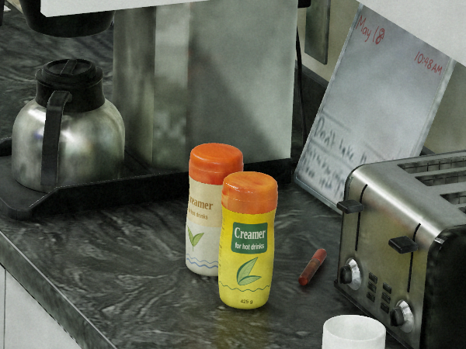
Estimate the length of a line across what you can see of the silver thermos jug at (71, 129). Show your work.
Real size ≈ 16.3 cm
Edges: (12, 132), (124, 127)
Apparent size = √((124 − 12)² + (132 − 127)²) = 112 px
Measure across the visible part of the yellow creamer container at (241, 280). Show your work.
Real size ≈ 7.2 cm
Edges: (219, 255), (273, 259)
Apparent size = √((273 − 219)² + (259 − 255)²) = 54 px
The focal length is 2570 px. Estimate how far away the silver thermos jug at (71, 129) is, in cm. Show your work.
Distance = focal length × real size / apparent size = 2570 × 16.3 / 112 = 374.0 cm
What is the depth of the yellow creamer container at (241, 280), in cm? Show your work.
Distance = focal length × real size / apparent size = 2570 × 7.2 / 54 = 342.7 cm
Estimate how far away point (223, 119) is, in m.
3.763
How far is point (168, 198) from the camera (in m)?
3.768
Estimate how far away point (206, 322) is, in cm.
338.4
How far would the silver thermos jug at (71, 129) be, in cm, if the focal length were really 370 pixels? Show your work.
Distance = focal length × real size / apparent size = 370 × 16.3 / 112 = 53.8 cm
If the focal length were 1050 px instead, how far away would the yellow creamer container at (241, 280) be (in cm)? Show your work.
Distance = focal length × real size / apparent size = 1050 × 7.2 / 54 = 140.0 cm
